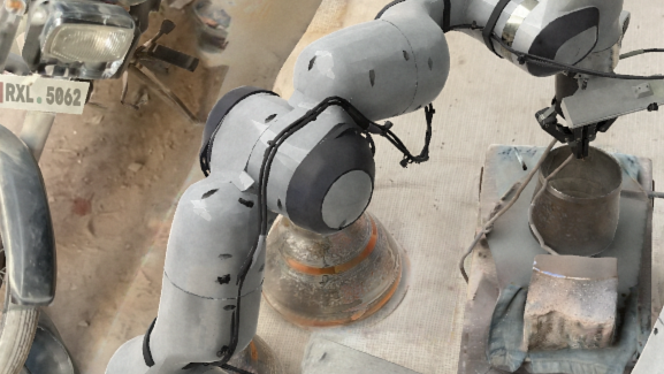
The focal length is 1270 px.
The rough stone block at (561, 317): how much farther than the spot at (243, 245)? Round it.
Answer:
0.4 m farther.
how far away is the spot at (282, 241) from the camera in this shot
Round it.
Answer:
About 2.2 m from the camera.
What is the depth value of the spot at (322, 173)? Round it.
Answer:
It's 1.3 m away.
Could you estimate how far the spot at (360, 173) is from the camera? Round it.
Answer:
It's roughly 1.3 m from the lens.
